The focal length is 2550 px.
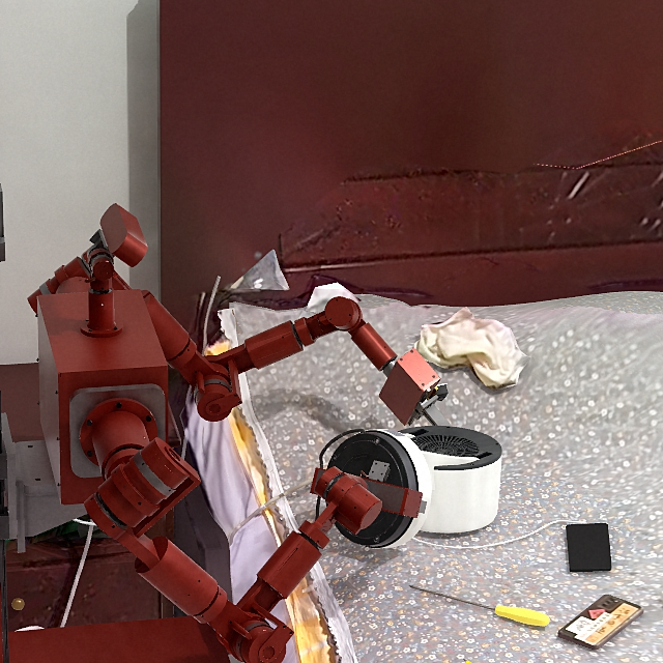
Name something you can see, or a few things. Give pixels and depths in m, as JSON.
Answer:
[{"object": "yellow handled screwdriver", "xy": [540, 620], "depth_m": 4.054}, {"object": "cream crumpled cloth", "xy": [450, 336], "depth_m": 4.724}]

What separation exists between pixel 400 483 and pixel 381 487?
0.158m

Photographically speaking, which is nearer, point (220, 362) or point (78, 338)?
point (78, 338)

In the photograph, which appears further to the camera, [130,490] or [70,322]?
[70,322]

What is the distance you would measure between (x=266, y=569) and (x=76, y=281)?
69.5 cm

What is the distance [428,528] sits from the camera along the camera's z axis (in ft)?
14.181

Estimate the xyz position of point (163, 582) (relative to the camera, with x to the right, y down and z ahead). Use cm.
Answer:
(-24.7, 36.8, 372.8)

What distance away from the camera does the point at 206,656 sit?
14.544 ft

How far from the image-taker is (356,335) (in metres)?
4.527

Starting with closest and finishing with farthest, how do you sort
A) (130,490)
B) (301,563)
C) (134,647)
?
(130,490) → (301,563) → (134,647)

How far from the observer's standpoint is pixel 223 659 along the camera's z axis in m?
4.425

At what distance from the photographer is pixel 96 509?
3658 millimetres

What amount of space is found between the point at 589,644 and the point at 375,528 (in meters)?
0.437

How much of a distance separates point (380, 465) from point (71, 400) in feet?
1.883

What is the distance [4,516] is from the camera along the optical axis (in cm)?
399.9

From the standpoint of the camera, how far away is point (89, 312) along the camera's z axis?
3.965m

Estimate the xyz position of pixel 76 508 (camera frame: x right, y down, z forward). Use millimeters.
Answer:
(-404, 280, 4032)

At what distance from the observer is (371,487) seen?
405.1cm
